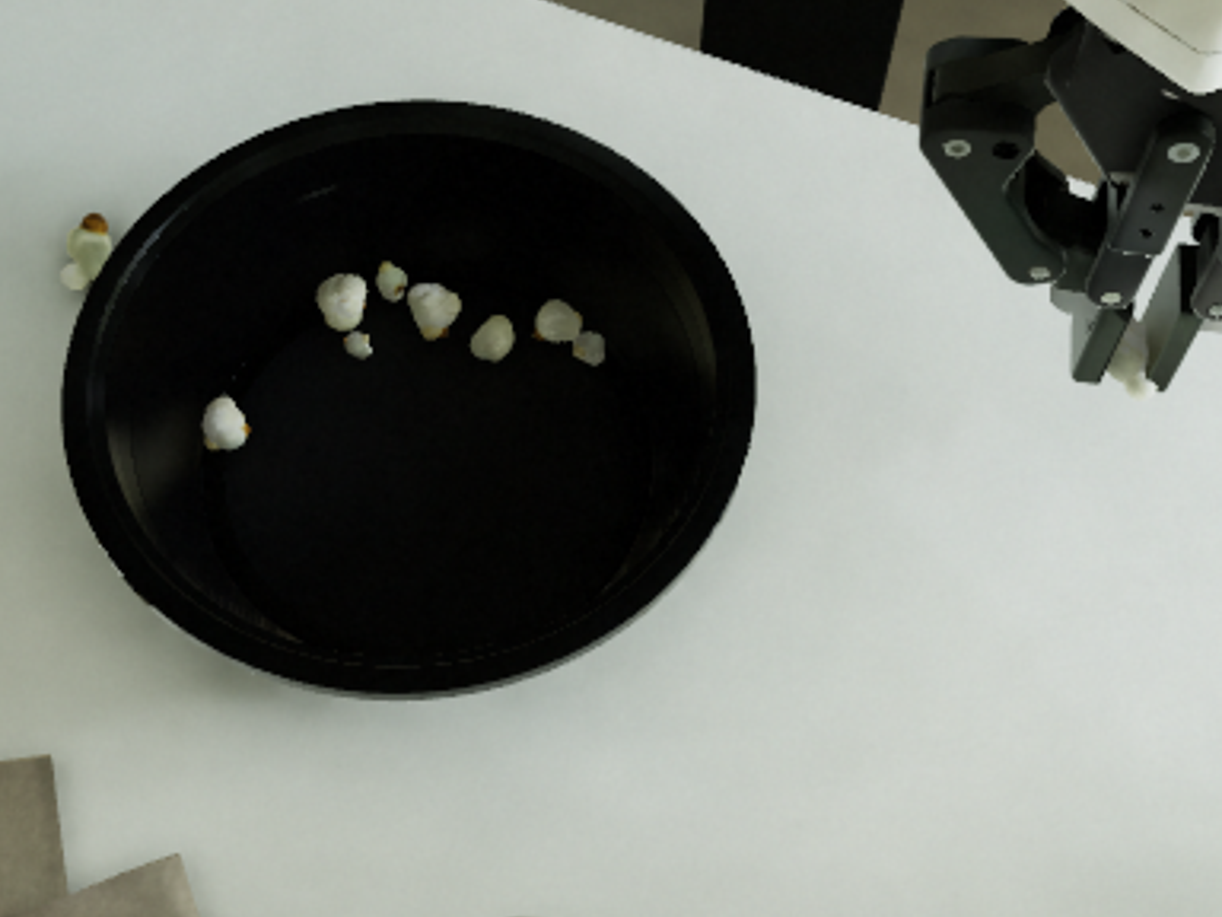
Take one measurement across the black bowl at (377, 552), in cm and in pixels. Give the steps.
Physical size: about 18.0 cm
Edges: (61, 399), (756, 399)
Size in the image = 756 - 61 = 695 px
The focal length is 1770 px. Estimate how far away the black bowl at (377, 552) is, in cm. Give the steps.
Distance from the camera = focal length * physical size / size in the image = 1770 * 18.0 / 695 = 45.8 cm
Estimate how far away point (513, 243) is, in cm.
53.2
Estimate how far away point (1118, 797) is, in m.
0.481
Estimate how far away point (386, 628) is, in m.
0.486
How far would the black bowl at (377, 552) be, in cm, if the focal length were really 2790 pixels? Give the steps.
Distance from the camera = focal length * physical size / size in the image = 2790 * 18.0 / 695 = 72.3 cm
